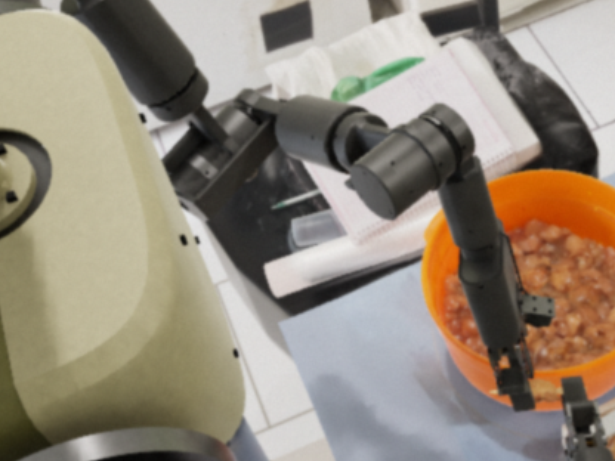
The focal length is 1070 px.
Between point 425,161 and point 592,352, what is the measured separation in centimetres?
54.7

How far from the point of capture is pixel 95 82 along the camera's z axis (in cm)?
68.7

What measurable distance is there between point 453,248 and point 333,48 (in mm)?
462

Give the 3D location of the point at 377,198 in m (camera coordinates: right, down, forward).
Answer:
(0.060, -0.027, 0.919)

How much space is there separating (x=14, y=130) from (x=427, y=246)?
759 millimetres

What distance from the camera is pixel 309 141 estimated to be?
3.367ft

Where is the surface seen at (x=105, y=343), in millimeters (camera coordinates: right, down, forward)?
(-105, 59, 572)

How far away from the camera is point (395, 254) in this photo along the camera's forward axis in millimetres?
1529

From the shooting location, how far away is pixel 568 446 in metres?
1.109

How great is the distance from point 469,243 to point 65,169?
0.460 metres

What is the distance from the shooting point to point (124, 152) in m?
0.648

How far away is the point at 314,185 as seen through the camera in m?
1.694

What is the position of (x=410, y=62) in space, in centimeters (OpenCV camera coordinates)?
(15.6, -25.4, 162.4)

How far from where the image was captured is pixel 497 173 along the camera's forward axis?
1.573 metres

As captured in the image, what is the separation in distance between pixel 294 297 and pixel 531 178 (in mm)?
398

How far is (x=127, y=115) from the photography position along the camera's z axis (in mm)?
677

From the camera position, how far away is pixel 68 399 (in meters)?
0.570

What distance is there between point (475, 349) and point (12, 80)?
2.632 feet
